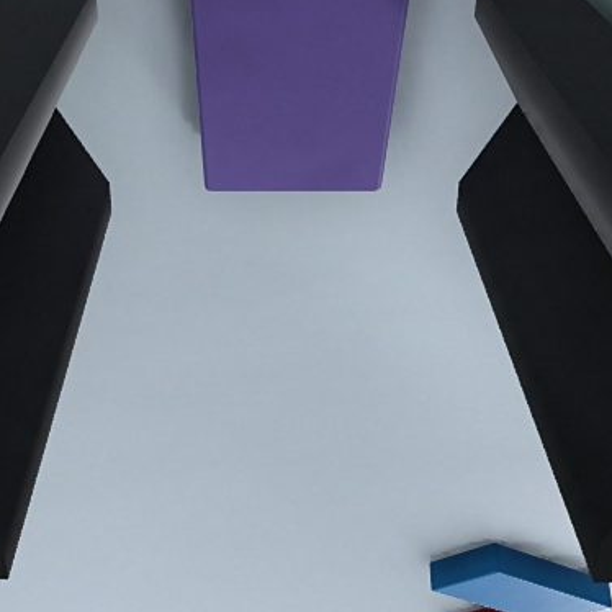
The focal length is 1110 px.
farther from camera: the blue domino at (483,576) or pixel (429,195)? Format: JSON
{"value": "blue domino at (483,576)"}
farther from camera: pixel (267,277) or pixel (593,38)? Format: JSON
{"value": "pixel (267,277)"}
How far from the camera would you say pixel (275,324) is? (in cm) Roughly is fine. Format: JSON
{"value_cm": 17}
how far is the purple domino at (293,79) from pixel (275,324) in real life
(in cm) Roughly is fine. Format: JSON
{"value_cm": 6}
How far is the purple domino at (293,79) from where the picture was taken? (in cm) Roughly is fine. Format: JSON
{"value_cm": 11}
